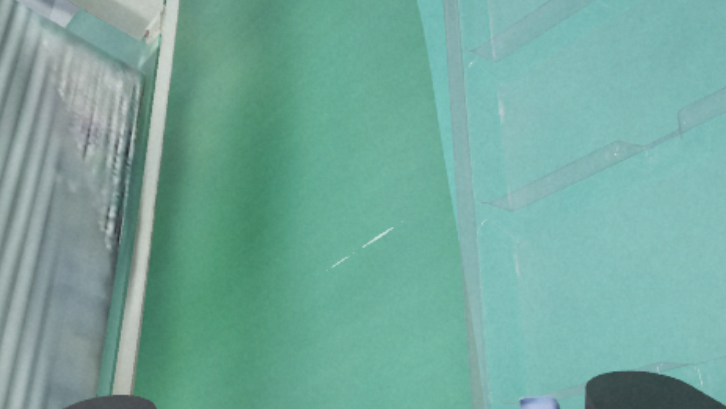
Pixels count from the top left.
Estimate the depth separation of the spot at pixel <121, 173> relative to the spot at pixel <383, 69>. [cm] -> Roughly 24.0 centimeters
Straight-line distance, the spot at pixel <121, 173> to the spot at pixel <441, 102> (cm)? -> Roughly 41.7 centimeters
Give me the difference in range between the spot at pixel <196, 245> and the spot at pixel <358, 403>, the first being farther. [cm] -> Roughly 20.6 centimeters
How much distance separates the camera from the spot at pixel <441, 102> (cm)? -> Roughly 44.2 centimeters
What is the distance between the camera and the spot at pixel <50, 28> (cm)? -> Roughly 77.1 centimeters
